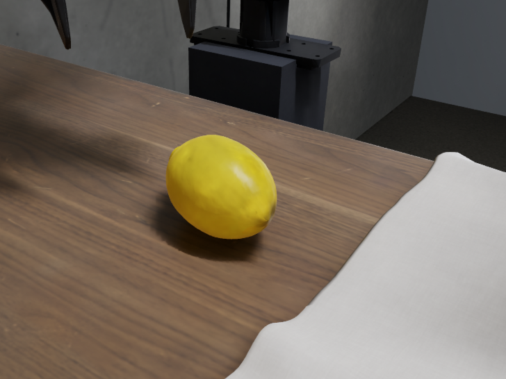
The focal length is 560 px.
The width across the yellow lemon works out to 0.074 meters.
By my estimate, the yellow lemon is 0.312 meters from the camera.
